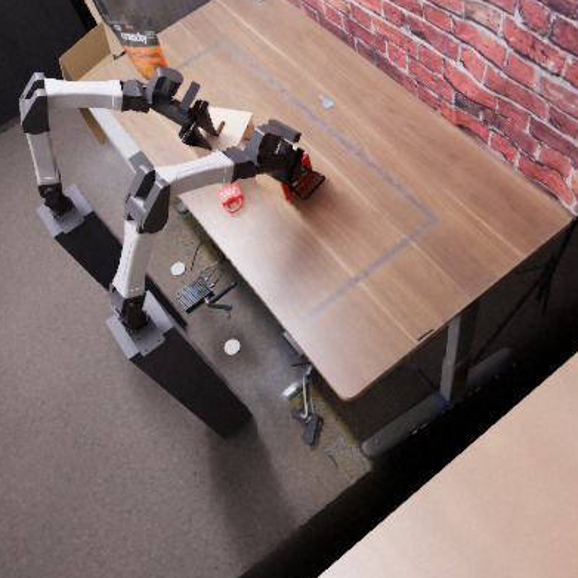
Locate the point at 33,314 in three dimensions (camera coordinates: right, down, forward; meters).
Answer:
(-1.163, 0.113, 2.719)

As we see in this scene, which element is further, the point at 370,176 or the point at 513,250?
the point at 370,176

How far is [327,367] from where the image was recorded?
1420 millimetres

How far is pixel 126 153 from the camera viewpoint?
8.765ft

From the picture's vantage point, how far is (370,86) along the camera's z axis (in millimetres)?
1799

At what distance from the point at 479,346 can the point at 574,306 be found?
390mm

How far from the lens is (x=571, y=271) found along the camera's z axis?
2.325 metres

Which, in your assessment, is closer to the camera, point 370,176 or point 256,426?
point 370,176

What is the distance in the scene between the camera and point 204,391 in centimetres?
191.5

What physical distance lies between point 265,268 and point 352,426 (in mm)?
901

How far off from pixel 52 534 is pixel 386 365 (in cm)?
157.2

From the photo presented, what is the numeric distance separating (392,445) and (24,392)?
5.063 ft

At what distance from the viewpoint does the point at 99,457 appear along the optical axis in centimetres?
235.1

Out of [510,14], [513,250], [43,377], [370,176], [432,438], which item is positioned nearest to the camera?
[510,14]

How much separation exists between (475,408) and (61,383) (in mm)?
1666

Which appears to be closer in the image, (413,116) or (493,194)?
(493,194)

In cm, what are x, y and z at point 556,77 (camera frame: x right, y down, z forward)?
(56.5, -44.6, 123.7)

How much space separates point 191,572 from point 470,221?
1514 millimetres

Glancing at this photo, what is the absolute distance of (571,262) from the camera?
2342 millimetres

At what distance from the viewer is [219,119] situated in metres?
1.702

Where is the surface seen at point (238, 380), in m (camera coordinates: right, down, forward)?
(-0.199, 0.362, 2.384)

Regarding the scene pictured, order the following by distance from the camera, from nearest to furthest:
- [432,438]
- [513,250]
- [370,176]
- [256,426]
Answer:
1. [513,250]
2. [370,176]
3. [432,438]
4. [256,426]

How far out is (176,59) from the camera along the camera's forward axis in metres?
2.024
